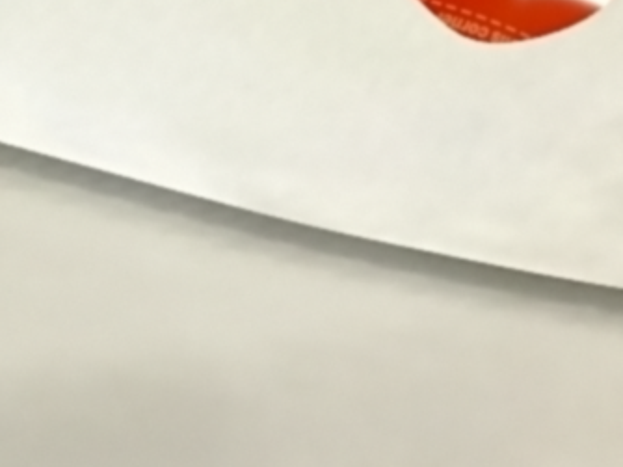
In this image, the depth of the spot at (432, 356) is roughly 61 centimeters.
The spot at (410, 309) sits 61 centimeters from the camera.
A straight line from the spot at (66, 13) to the spot at (603, 198) would be 8 centimeters long.
